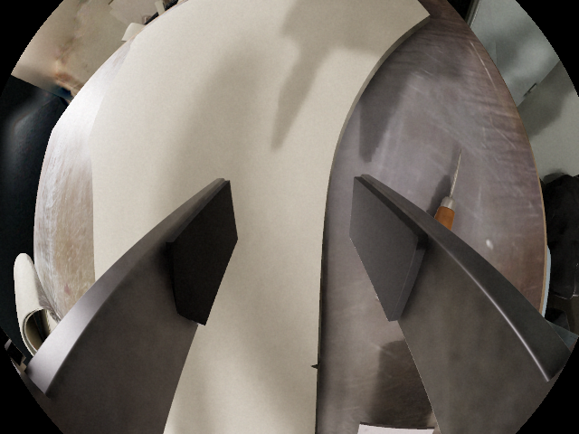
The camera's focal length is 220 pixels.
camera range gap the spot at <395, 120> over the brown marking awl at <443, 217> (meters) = 0.025
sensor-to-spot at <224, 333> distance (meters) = 0.132
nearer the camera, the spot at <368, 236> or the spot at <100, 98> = spot at <368, 236>
